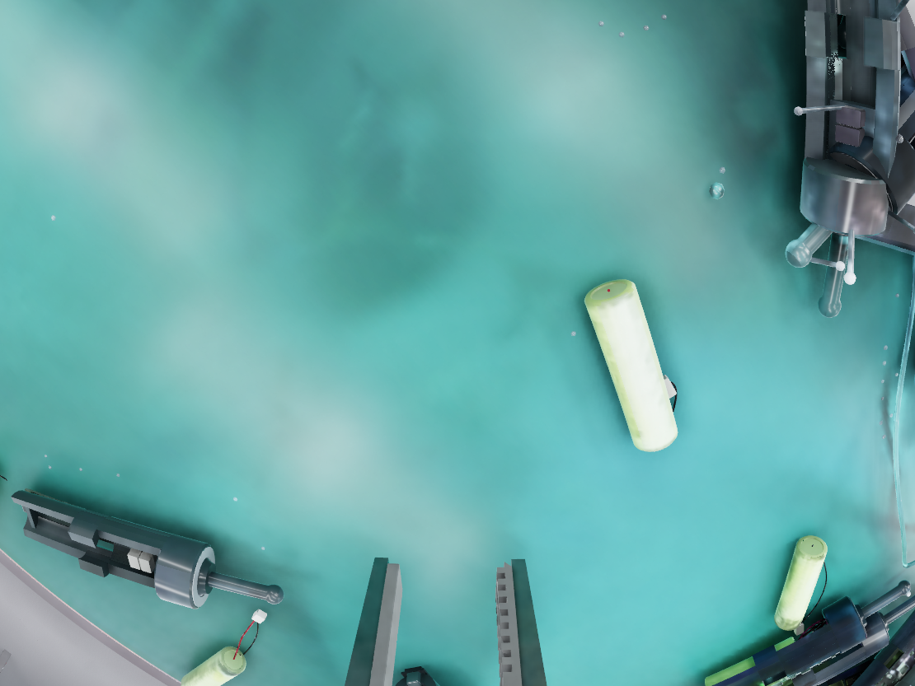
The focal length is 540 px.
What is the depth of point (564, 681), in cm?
23.1
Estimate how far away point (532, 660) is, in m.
0.105
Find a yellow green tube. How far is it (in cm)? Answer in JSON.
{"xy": [626, 357], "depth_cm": 14.0}
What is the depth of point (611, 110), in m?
0.125
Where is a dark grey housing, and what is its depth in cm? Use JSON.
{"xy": [61, 529], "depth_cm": 17.9}
